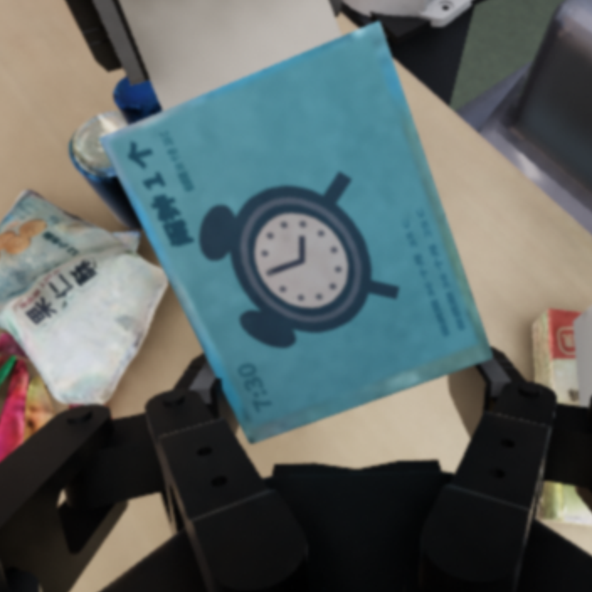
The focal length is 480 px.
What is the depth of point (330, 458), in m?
0.350
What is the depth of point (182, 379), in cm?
12.9
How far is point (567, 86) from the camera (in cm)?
55.3
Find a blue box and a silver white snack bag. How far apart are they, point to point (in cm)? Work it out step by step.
Blue box: pixel (375, 295), depth ≈ 11.8 cm
Silver white snack bag: pixel (84, 308), depth ≈ 33.7 cm
Gap across the image ≈ 19.6 cm
Depth gap = 33.7 - 11.8 = 21.9 cm
Total distance = √(gap across the image² + depth gap²) = √(19.6² + 21.9²) = 29.4 cm
